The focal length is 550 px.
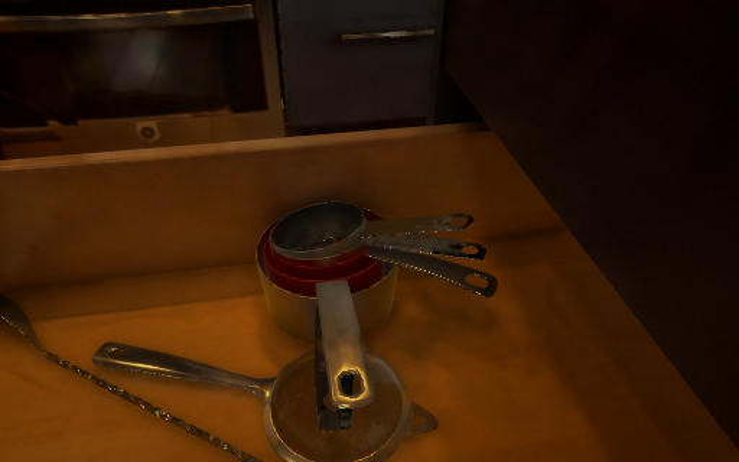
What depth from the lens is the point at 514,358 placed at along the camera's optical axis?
313 millimetres

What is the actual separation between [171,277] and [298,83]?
1.253m

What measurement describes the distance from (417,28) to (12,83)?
3.377 feet

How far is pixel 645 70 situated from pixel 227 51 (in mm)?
1347

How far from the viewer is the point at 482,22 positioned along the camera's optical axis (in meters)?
0.280

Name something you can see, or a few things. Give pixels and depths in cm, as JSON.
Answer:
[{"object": "bar spoon", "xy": [10, 315], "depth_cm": 32.7}, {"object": "large measuring cup", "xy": [344, 345], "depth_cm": 25.4}, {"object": "steel measuring cups", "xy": [286, 311], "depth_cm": 30.3}]

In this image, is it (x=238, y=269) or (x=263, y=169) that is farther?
(x=238, y=269)

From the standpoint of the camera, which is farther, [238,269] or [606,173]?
[238,269]

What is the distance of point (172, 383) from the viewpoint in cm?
29.7

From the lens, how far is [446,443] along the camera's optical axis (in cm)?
27.1

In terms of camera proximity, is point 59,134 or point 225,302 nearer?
point 225,302

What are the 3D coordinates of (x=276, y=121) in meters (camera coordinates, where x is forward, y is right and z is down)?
(1.516, -0.258, -0.302)

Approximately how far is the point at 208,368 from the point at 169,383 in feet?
0.074

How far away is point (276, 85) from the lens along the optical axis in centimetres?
145.3

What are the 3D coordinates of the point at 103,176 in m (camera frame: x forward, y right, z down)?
(0.315, -0.153, -0.031)

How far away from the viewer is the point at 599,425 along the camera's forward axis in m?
0.280

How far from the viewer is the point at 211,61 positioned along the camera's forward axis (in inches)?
54.23

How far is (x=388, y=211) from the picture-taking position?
0.369 metres
